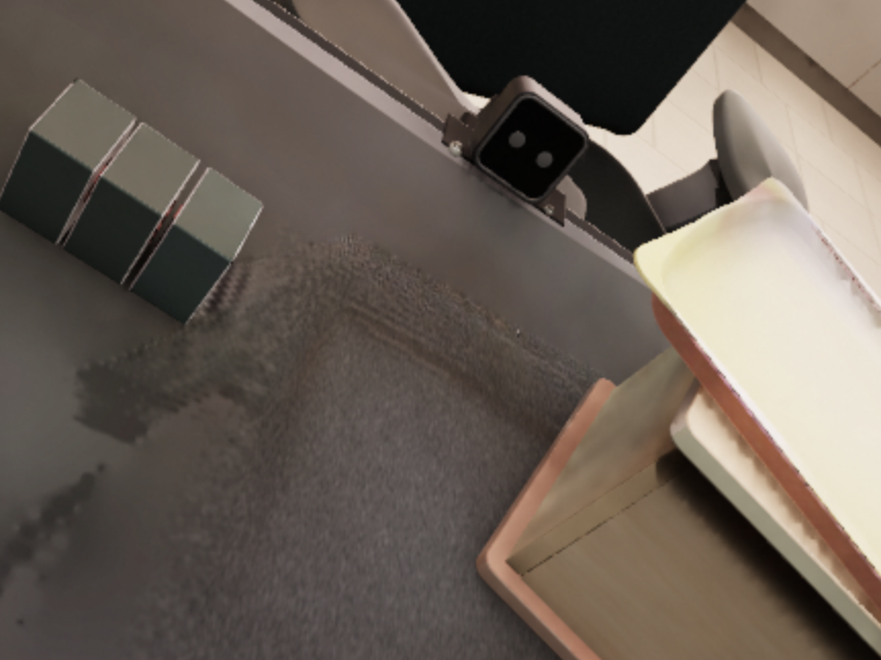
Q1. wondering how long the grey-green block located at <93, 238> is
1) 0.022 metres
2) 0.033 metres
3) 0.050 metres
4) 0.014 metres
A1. 3

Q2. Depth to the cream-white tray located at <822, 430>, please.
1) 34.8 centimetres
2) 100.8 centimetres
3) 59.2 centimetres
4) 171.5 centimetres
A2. 1

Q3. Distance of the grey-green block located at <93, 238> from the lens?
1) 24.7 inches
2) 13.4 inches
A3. 2

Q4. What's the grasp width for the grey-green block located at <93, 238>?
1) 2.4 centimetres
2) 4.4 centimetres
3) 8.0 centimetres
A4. 1

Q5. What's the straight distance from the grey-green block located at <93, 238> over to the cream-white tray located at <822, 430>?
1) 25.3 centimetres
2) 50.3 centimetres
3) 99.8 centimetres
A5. 1

